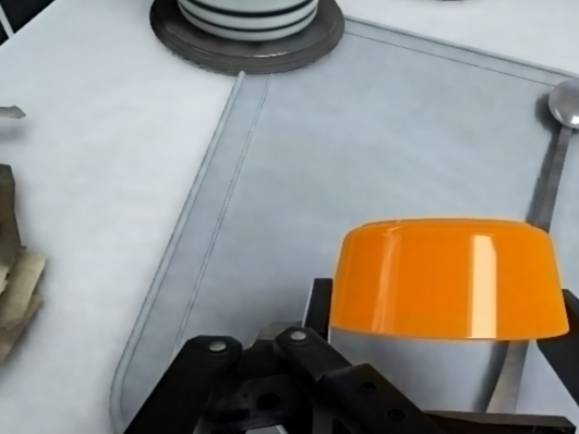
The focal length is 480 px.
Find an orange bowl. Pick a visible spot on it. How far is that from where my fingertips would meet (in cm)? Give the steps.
Where the fingertips would meet: at (433, 299), depth ~ 16.9 cm
Orange bowl: at (380, 275), depth ~ 12.8 cm
Ahead = object depth - fingertip depth = 12.8 - 16.9 = -4.1 cm
Right of the fingertips ~ -2.2 cm
Down from the fingertips ~ -0.8 cm
Distance = sqrt(ahead**2 + right**2 + down**2) = sqrt((-4.1)**2 + (-2.2)**2 + (-0.8)**2) = 4.7 cm
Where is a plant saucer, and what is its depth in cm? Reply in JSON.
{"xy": [324, 41], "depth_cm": 34.9}
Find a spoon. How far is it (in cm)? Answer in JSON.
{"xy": [574, 101], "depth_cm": 32.7}
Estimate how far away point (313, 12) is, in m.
0.349
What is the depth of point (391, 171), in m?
0.298
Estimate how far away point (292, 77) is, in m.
0.335
